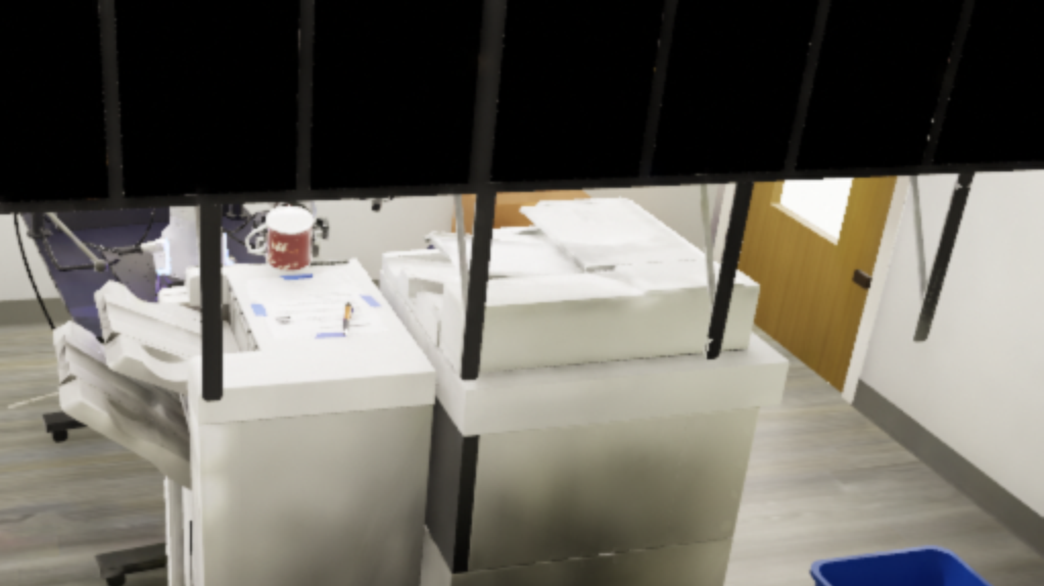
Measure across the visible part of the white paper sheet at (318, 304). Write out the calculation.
Real size: about 23.8 cm
Edges: (253, 312), (373, 299)
Apparent size = sqrt((373 - 253)^2 + (312 - 299)^2) = 121 px
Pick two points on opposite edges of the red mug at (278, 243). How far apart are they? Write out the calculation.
Real size: about 12.5 cm
Edges: (278, 206), (278, 271)
Apparent size = 271 - 206 = 65 px
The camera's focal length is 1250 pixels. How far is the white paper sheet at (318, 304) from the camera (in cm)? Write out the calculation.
Depth = focal length * real size / apparent size = 1250 * 23.8 / 121 = 245.9 cm
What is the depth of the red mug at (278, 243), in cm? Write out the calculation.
Depth = focal length * real size / apparent size = 1250 * 12.5 / 65 = 240.4 cm
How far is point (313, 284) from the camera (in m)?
2.422
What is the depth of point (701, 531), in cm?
229.6
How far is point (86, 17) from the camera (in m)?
1.499
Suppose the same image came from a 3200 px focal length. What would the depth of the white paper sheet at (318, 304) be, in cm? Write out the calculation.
Depth = focal length * real size / apparent size = 3200 * 23.8 / 121 = 629.4 cm
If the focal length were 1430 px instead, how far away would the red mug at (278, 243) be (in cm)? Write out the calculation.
Depth = focal length * real size / apparent size = 1430 * 12.5 / 65 = 275.0 cm
